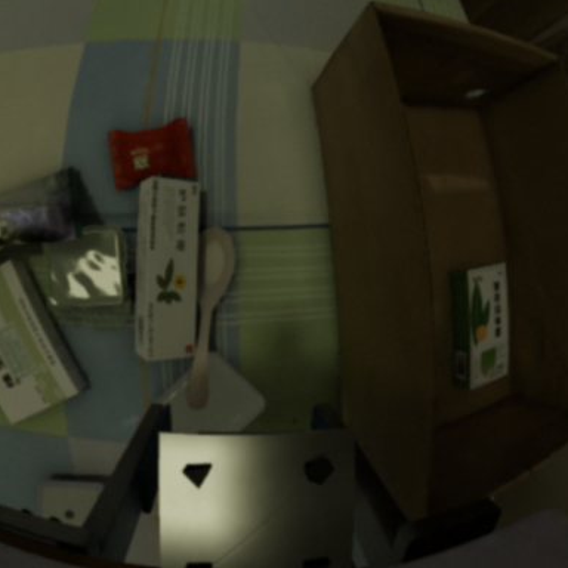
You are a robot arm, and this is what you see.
[request] I'd like the distance from the camera to the red snack packet located at (147, 163).
[reply] Around 24.4cm
[request] I'd like to know which is nearer the camera: the green white medicine box located at (474, 308) or the white ointment box located at (169, 265).
[reply] The white ointment box
[request] depth from camera for the white medicine tablet box located at (12, 317)
[reply] Around 21.3cm
[request] Please tell me the depth of the surface at (488, 25) as seen from the camera.
[reply] Around 58.1cm
[request] Find the depth of the surface at (127, 88).
[reply] Around 25.0cm
[request] how far past the surface at (61, 179) is the surface at (326, 48), depth-wise
[reply] Around 6.5cm
